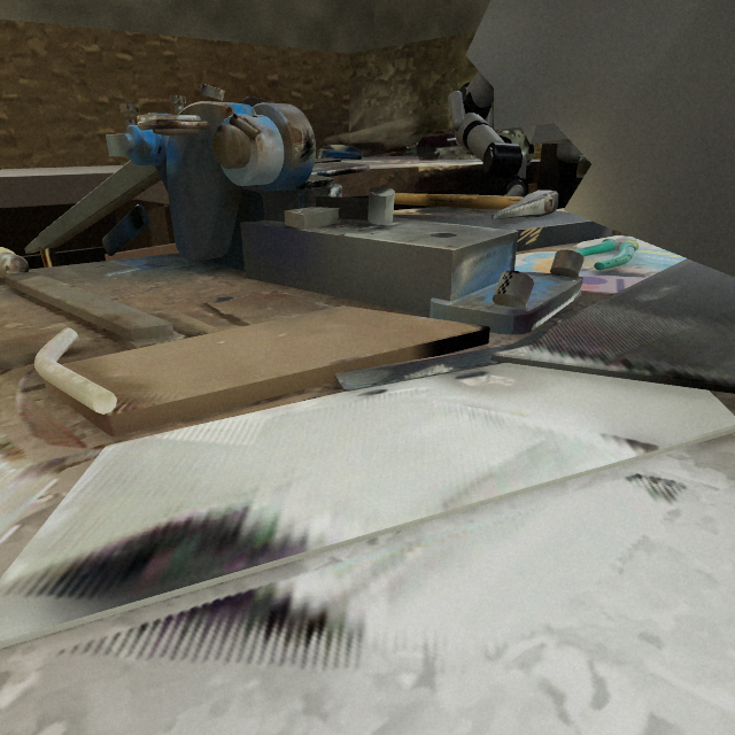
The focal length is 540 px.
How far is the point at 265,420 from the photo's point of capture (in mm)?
213

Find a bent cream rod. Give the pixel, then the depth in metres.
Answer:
[64, 381], 0.221 metres

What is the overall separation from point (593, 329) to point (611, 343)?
2.2 centimetres

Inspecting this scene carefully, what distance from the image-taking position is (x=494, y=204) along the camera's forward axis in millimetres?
638

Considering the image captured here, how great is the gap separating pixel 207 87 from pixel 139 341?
0.682 feet

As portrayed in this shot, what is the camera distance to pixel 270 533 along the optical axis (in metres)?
0.15

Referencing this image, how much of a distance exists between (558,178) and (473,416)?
1.27 metres

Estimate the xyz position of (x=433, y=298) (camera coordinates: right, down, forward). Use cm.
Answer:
(4.1, -4.3, 33.5)

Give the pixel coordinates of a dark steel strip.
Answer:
[431,370]

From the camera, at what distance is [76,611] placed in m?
0.13

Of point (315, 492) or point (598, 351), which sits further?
point (598, 351)

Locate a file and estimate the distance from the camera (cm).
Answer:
(61, 291), 36.2 cm

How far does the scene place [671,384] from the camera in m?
0.23

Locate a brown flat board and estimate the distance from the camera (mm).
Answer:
(221, 374), 237 mm

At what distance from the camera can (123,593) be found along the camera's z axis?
133mm

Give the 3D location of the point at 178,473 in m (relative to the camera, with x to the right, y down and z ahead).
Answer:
(-0.063, 0.035, 0.180)

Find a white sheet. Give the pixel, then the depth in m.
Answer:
[549,424], 0.207 m

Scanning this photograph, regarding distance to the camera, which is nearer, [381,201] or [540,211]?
[381,201]

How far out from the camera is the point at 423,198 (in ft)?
2.27

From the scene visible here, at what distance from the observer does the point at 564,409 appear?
0.718ft

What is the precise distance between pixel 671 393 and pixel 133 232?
0.47 meters

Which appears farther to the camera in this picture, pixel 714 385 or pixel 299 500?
pixel 714 385
